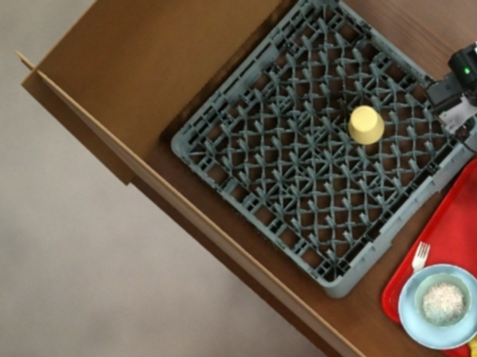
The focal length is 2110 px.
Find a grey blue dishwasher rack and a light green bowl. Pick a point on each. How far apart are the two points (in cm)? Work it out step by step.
Grey blue dishwasher rack: pixel (183, 136), depth ≈ 459.4 cm
Light green bowl: pixel (454, 280), depth ≈ 446.6 cm
Difference in the image plane ≈ 65.6 cm
Depth difference = 459.4 − 446.6 = 12.8 cm
Distance = √(difference in the image plane² + depth difference²) = √(65.6² + 12.8²) = 66.8 cm
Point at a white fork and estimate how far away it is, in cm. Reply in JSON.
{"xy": [417, 260], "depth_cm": 452.0}
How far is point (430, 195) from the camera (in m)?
4.52
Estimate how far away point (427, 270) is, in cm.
449.8
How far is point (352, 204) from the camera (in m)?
4.58
